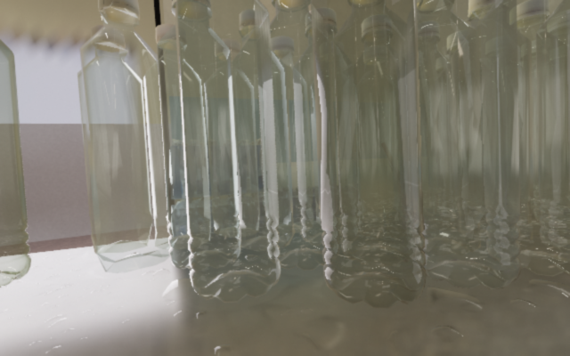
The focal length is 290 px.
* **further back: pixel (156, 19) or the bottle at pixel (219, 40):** pixel (156, 19)
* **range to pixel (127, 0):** 227 mm
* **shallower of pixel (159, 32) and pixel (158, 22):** pixel (159, 32)
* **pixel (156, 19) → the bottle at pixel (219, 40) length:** 1295 mm
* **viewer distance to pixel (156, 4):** 1196 mm
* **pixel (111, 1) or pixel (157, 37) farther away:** pixel (157, 37)
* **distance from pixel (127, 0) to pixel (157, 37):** 57 mm
